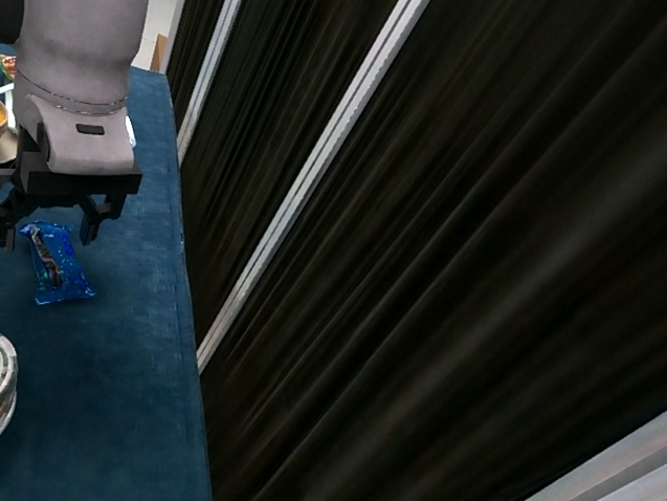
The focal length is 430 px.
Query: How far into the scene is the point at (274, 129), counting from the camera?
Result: ~72.0 cm
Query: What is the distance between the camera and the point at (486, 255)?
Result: ~35.3 cm
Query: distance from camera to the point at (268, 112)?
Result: ~73.9 cm
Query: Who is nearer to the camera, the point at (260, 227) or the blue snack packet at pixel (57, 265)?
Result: the blue snack packet at pixel (57, 265)
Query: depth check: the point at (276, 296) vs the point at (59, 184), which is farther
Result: the point at (276, 296)
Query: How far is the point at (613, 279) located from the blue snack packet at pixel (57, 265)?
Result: ~52.7 cm
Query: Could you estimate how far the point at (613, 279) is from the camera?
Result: ~27.0 cm
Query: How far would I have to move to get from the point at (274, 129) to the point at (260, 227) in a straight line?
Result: ~17.0 cm
